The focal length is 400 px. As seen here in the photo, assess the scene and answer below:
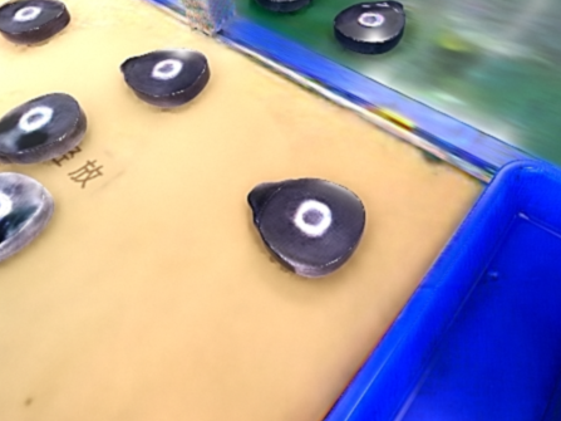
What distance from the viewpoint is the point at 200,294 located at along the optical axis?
10.62 inches

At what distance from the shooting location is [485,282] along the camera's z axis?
9.76 inches

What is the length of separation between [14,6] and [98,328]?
0.400 metres

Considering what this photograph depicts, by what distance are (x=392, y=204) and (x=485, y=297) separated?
0.285 feet

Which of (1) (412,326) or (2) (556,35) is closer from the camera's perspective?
(1) (412,326)

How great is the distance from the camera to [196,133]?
13.78 inches

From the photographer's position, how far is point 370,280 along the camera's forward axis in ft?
0.848

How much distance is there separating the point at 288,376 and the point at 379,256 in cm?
9.3

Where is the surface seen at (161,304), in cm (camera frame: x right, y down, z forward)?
(-7.4, 5.9, 27.0)

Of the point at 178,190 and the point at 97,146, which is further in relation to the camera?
the point at 97,146

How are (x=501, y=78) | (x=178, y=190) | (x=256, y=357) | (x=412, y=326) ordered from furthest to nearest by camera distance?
(x=501, y=78)
(x=178, y=190)
(x=256, y=357)
(x=412, y=326)

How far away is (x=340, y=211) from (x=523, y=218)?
13.0 centimetres

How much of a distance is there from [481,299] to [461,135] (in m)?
0.134

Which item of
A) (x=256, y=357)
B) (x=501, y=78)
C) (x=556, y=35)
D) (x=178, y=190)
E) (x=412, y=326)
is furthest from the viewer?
(x=556, y=35)

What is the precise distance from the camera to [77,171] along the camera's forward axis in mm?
342

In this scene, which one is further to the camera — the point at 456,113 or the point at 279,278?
the point at 456,113

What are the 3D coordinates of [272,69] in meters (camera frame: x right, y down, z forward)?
(-0.006, -0.136, 0.387)

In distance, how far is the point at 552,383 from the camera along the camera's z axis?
213 mm

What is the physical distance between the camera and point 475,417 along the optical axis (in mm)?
210

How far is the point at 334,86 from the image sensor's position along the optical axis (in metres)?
0.355

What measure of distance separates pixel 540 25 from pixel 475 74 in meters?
0.111

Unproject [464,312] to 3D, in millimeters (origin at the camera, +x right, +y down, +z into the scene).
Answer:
(114, 62, 240)

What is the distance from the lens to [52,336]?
0.269 meters
